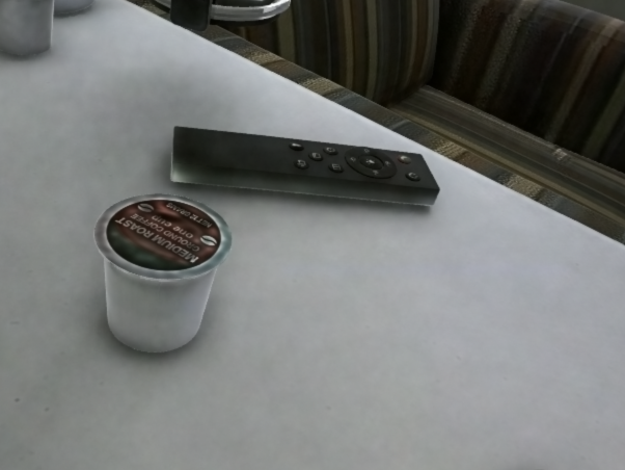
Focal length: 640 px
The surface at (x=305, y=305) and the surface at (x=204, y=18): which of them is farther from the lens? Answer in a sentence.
It would be the surface at (x=204, y=18).

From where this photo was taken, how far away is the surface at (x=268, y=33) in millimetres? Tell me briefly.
Looks like 731 mm.

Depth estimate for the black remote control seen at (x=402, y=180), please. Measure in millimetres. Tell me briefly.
364 mm or so.

